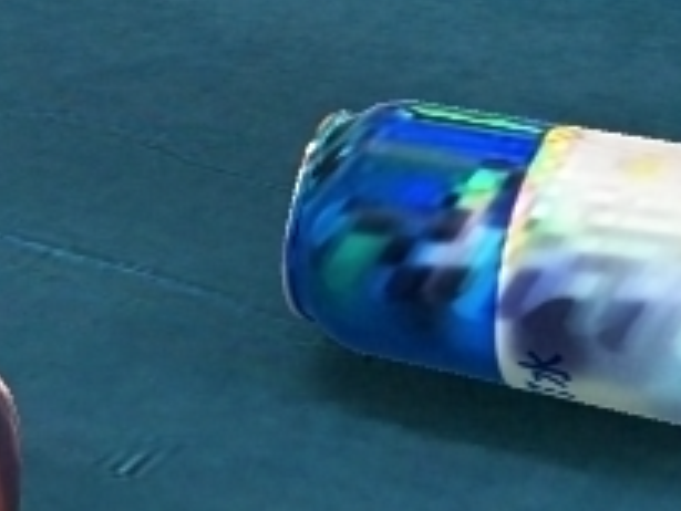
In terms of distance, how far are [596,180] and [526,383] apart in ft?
0.175

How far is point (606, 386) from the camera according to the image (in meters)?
0.402

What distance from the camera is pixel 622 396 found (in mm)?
403

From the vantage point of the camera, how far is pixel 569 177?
15.81 inches

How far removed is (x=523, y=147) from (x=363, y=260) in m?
0.047

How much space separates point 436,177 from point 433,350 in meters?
0.043

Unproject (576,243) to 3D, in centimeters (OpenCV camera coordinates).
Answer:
(5.4, -0.3, 39.4)

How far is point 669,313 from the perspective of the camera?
38.5 centimetres

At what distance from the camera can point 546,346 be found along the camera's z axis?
1.317 feet

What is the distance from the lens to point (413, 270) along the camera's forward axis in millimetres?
409

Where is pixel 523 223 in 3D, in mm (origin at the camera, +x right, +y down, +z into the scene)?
(42, -7, 399)

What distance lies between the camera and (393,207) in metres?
0.411

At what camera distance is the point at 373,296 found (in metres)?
0.415

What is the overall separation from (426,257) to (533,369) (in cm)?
3.7

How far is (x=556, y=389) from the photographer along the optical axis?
414 millimetres

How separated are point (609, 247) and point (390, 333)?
0.061 metres

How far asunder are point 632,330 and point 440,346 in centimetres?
5.1

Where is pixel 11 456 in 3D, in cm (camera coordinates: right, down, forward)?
(-6.5, 4.0, 34.7)
